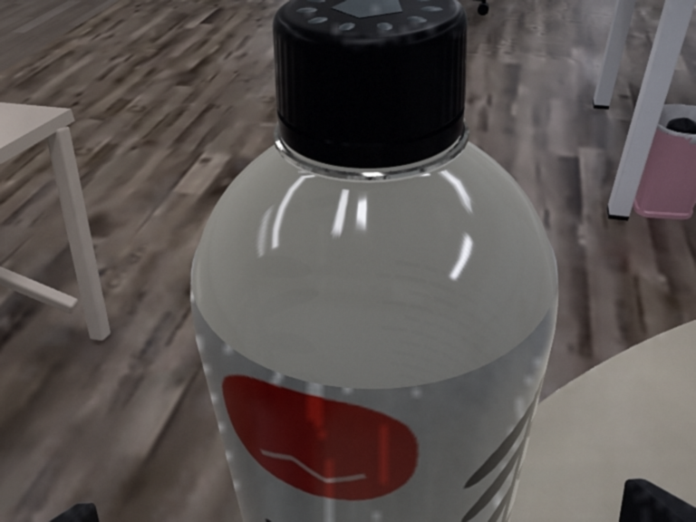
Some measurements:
<question>How far are the point at (173, 370) and the point at (73, 221) from each other in inches?</question>
<answer>14.2</answer>
<question>How much extra distance from the camera does the point at (173, 370) have compared with the point at (507, 520) in inches?</question>
<answer>45.4</answer>
<question>Depth of the point at (427, 123) from the viewer in inches?</question>
<answer>3.7</answer>
<question>closer one? the point at (320, 97) / the point at (73, 221)</question>
<answer>point at (320, 97)</answer>
<question>What's the camera's distance to the point at (164, 282) in inches?</question>
<answer>60.0</answer>
<question>What's the distance from my viewpoint to the point at (251, 430) in inches?</question>
<answer>4.5</answer>
